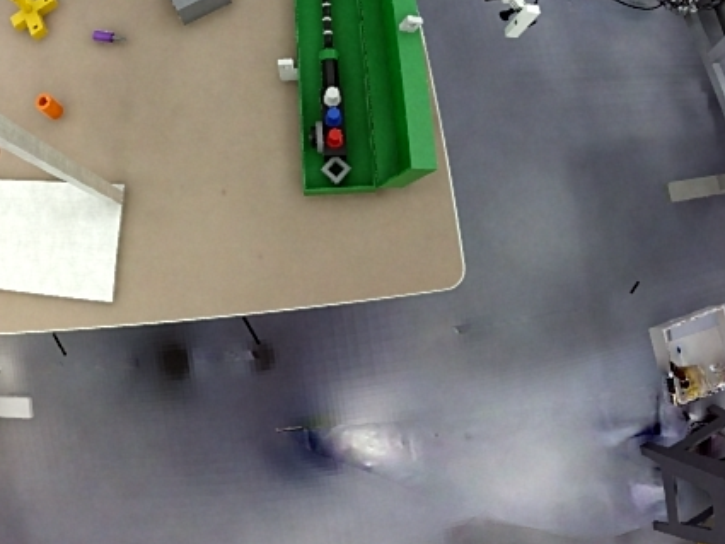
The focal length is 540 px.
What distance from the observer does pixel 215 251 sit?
2.375ft

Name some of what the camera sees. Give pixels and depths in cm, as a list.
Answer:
- yellow cross-shaped block (26, 0): 68.4 cm

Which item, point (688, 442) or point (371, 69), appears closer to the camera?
point (371, 69)

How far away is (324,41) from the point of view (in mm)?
732

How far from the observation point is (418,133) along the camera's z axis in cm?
63.2

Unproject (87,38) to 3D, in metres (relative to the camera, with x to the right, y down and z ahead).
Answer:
(-0.441, -0.374, 0.730)

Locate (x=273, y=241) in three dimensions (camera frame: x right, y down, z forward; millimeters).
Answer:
(-122, -42, 731)

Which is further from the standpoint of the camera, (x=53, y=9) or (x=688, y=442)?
(x=688, y=442)

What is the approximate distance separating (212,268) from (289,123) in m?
0.234

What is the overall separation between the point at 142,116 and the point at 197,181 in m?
0.137

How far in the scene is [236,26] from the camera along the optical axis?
2.457ft

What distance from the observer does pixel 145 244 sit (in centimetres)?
71.7

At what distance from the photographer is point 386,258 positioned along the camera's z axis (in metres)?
0.741

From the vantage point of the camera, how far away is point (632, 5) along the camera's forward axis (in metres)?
1.781

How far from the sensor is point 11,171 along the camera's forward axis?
0.707m

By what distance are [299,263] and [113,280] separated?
10.49 inches

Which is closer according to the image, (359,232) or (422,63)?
(422,63)

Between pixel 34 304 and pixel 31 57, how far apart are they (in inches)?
16.25
